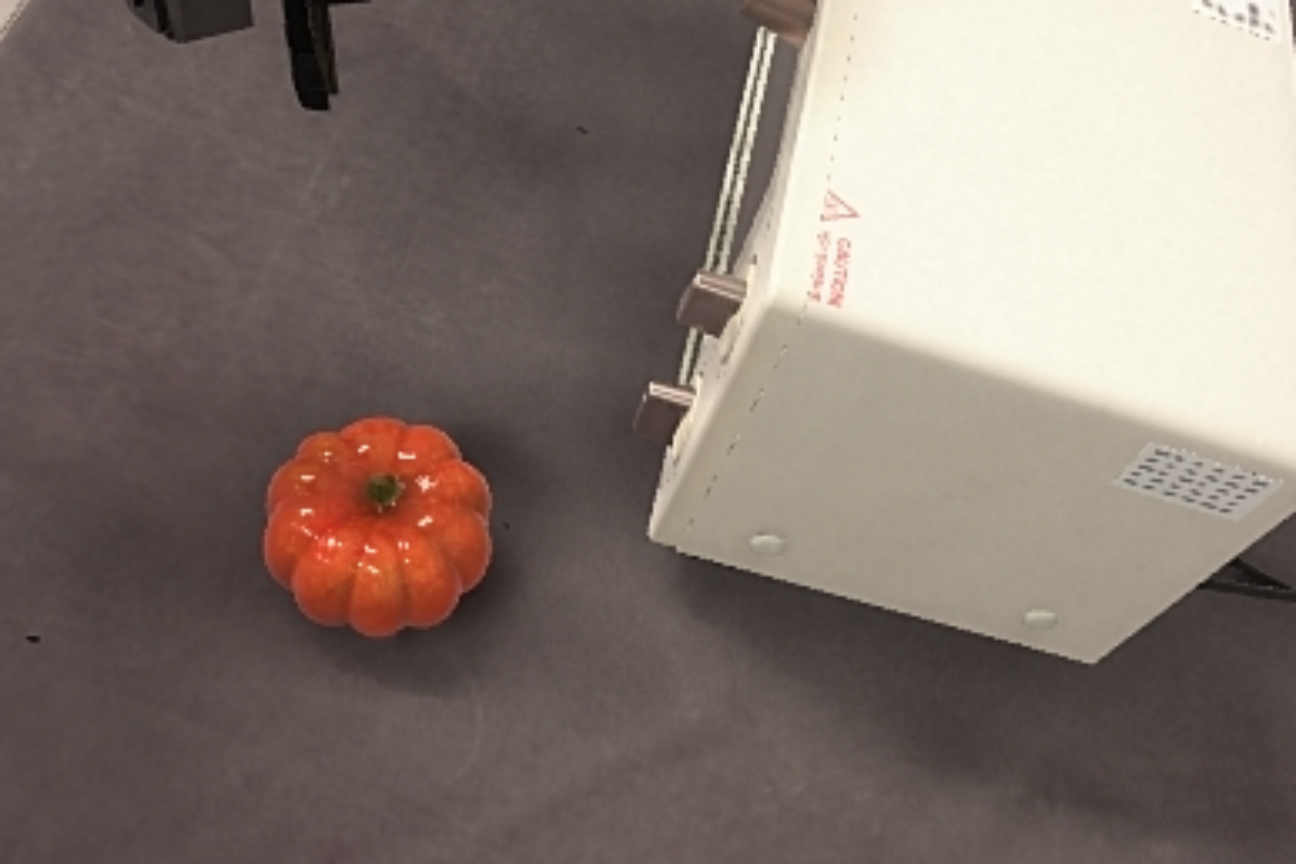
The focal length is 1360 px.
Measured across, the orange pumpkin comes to 8 cm.
